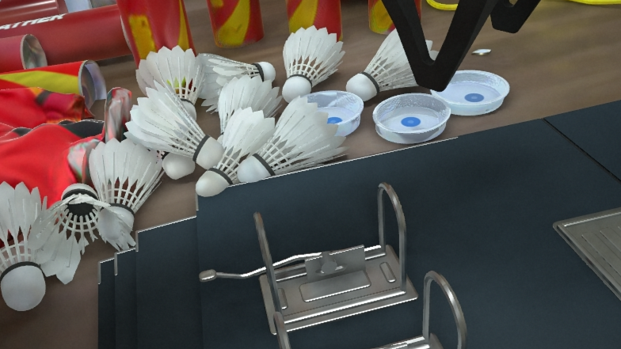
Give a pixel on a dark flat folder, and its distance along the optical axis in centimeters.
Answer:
(106, 282), 32.8 centimeters

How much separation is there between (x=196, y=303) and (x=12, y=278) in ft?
0.366

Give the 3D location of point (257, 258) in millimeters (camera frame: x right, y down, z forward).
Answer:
(-33, 52, 320)

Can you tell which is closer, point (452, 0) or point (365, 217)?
point (365, 217)

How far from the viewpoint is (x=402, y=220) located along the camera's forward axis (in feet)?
0.845

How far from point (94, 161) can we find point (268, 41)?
0.315 meters

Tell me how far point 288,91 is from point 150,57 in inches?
5.29

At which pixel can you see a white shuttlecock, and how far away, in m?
[247,131], 0.396 m

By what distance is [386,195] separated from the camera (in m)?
0.356

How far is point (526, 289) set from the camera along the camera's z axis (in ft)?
0.929

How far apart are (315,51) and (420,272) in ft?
0.883

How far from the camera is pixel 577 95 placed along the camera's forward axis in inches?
17.94

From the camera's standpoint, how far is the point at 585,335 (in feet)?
0.847

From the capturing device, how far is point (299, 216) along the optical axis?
348mm

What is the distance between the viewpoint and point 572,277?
0.287 m

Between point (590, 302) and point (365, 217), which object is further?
point (365, 217)

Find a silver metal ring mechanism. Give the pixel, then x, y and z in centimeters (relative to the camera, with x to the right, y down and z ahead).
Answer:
(360,270), at (2.8, 5.4, 30.0)

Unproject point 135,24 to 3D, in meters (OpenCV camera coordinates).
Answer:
(-0.166, -0.142, 0.478)

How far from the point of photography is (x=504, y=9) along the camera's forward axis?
306 millimetres

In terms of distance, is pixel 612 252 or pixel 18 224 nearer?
pixel 612 252
